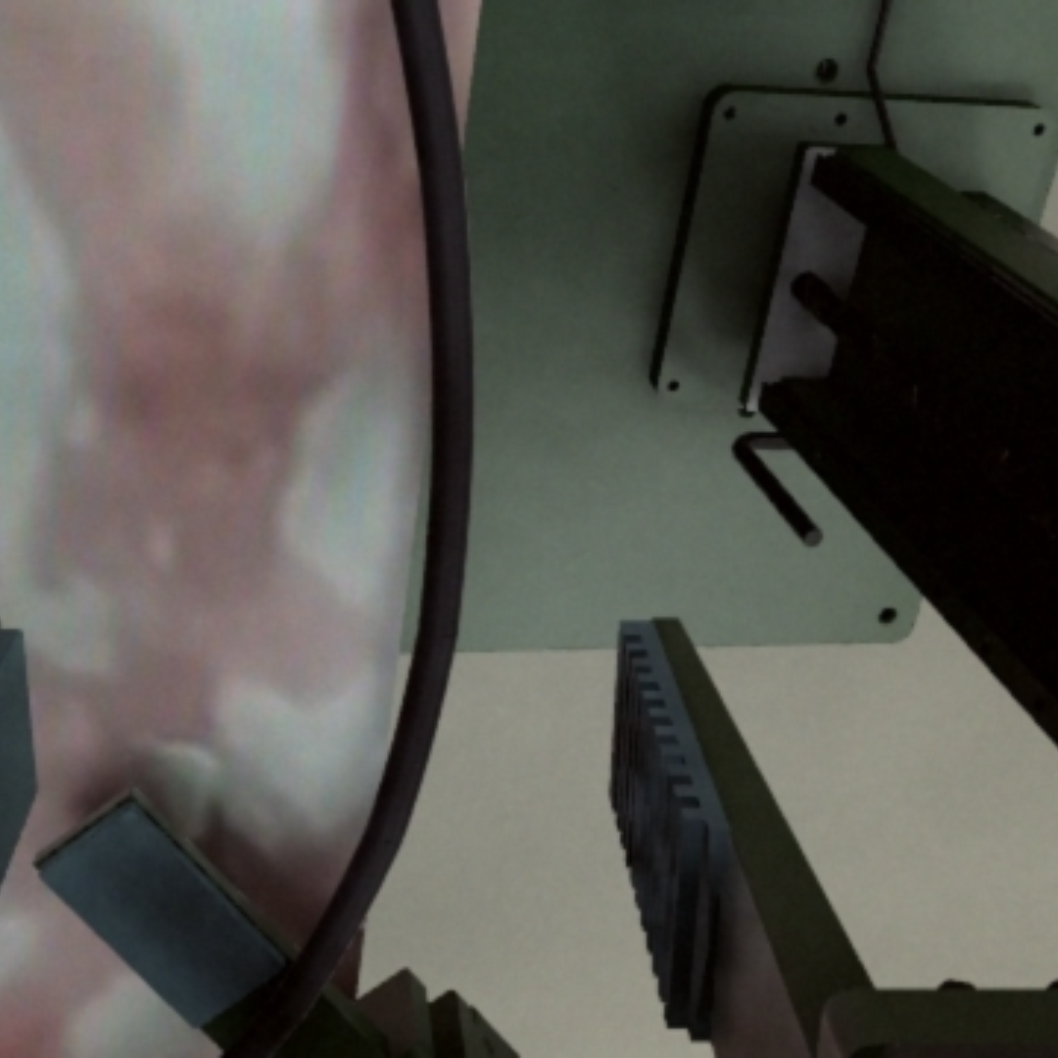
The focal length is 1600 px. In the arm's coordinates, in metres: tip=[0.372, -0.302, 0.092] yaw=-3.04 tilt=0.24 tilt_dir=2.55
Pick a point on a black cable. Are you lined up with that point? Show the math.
Black cable: pixel (459, 401)
Spot straight below the gripper: (237, 368)
Gap right in the image: about 0.036 m
Gap up in the image: about -0.001 m
Image right, in the arm's axes = (cos(yaw), sin(yaw)) = (cos(-3.04), sin(-3.04)) = (-0.995, -0.101)
Image up, in the arm's axes = (-sin(yaw), cos(yaw)) = (0.101, -0.995)
Move = gap right * image right + gap up * image up = 0.036 * (-0.995, -0.101) + (-0.001) * (0.101, -0.995) = (-0.036, -0.003) m
Target = tip + move = (0.372, -0.302) + (-0.036, -0.003) = (0.336, -0.305) m
Length of the move = sqrt((-0.036)^2 + (-0.003)^2) = 0.036 m
Lined up (within 0.02 m)? 0.036 >= 0.02, so no
